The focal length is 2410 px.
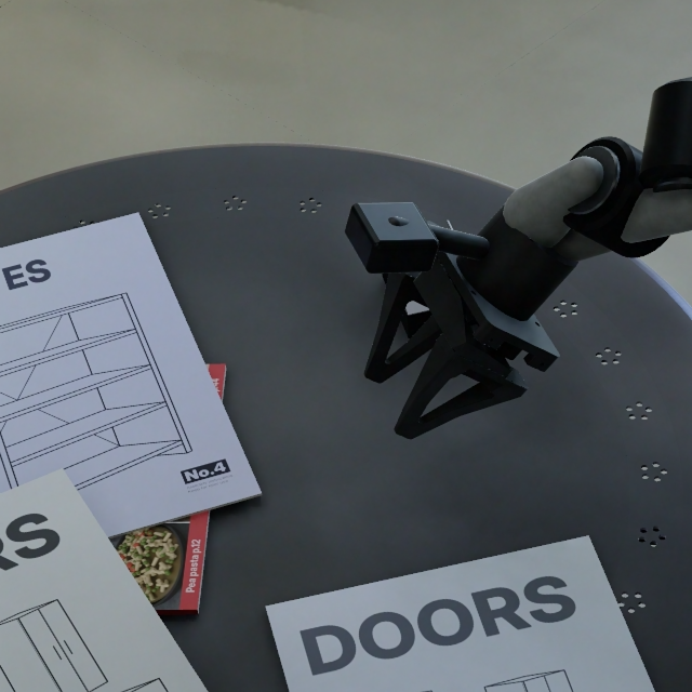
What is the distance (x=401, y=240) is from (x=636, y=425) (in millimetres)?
259

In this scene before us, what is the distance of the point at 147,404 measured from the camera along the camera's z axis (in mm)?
1567

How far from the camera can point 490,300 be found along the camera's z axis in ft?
4.624

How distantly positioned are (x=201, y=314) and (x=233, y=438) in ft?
0.429

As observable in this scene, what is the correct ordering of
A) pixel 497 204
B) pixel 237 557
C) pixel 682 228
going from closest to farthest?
pixel 682 228
pixel 237 557
pixel 497 204

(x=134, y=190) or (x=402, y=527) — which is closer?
(x=402, y=527)

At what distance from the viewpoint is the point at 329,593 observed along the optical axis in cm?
144.6

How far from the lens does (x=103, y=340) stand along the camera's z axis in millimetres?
1615

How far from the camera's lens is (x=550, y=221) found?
4.530 feet

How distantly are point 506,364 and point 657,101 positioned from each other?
184 mm

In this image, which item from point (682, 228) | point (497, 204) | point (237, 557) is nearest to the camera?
point (682, 228)

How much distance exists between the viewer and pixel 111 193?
1740 millimetres

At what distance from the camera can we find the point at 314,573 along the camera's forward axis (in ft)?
4.794

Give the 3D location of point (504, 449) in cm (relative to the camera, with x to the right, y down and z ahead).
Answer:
(10.1, 6.6, 152.9)

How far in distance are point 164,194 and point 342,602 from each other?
41.7cm

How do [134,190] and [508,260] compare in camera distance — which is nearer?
[508,260]

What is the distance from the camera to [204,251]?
168.7 centimetres

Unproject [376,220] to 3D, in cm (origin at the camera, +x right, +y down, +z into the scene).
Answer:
(1.8, -7.2, 137.1)

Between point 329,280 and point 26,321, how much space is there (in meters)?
0.209

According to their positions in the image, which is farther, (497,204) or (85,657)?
(497,204)

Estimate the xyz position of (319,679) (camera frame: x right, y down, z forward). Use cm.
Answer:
(-1.5, 19.4, 139.8)

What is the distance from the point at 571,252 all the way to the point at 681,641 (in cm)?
23.7

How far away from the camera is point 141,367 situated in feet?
5.228
